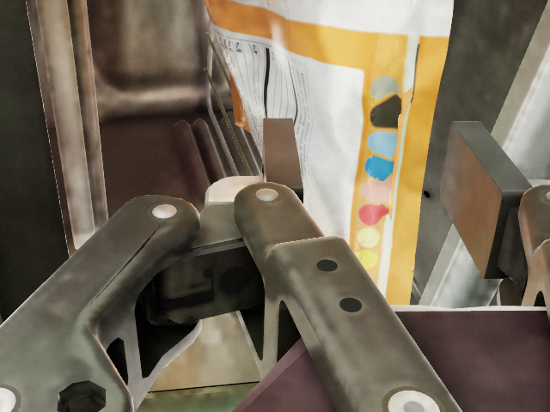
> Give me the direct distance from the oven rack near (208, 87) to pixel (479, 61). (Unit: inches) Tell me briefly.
The real-world distance between the oven rack near (208, 87) and pixel (479, 61) is approximately 7.5 in.
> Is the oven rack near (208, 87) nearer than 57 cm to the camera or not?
Yes
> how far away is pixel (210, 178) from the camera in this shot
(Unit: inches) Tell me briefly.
In camera coordinates, pixel (210, 178) has a depth of 14.9 in.
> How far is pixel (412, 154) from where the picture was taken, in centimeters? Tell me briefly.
Pixel (412, 154) appears at a camera distance of 16.7 cm.
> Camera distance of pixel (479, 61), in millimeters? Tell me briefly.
The distance from the camera to pixel (479, 61) is 258 mm.
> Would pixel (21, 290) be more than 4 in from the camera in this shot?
Yes
